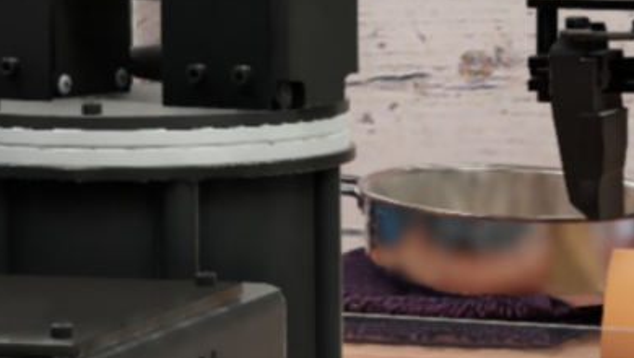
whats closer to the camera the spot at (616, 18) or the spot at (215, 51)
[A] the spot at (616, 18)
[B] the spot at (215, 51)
[B] the spot at (215, 51)
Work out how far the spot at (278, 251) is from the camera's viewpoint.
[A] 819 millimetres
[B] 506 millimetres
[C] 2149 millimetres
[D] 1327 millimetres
[A] 819 millimetres
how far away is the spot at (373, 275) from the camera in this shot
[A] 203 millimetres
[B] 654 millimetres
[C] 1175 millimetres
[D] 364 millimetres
[C] 1175 millimetres
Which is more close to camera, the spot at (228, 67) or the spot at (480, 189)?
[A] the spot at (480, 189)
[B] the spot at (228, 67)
[B] the spot at (228, 67)
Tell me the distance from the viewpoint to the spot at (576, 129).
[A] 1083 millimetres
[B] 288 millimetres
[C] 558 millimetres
[A] 1083 millimetres
